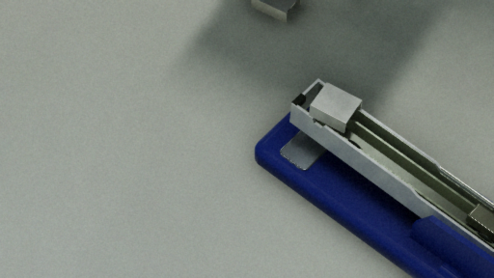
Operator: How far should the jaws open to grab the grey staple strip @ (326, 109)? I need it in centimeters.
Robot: 1.4cm.
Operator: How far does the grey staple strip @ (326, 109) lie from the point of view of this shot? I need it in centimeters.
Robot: 32.9cm.
